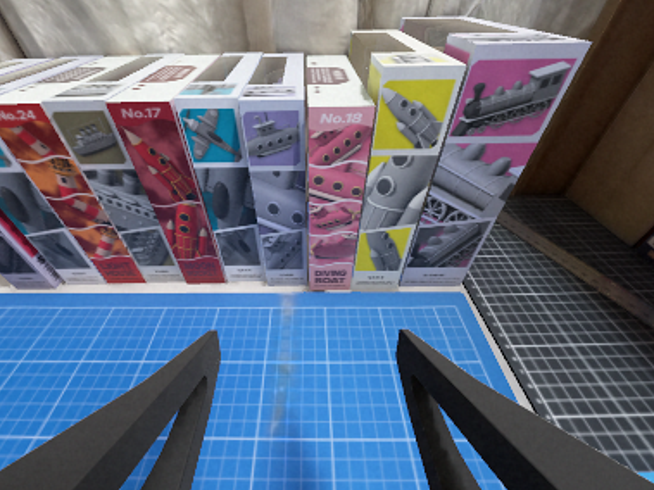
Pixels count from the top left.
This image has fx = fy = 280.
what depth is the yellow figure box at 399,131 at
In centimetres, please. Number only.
17.7

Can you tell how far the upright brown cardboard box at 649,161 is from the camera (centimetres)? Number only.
31.7

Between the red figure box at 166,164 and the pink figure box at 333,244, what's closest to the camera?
red figure box

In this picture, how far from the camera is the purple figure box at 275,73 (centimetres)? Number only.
20.8

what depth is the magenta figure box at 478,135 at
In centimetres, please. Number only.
18.5

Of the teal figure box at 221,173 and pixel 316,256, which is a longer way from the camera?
pixel 316,256

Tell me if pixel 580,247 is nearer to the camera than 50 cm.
Yep

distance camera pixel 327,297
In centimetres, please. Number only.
27.9

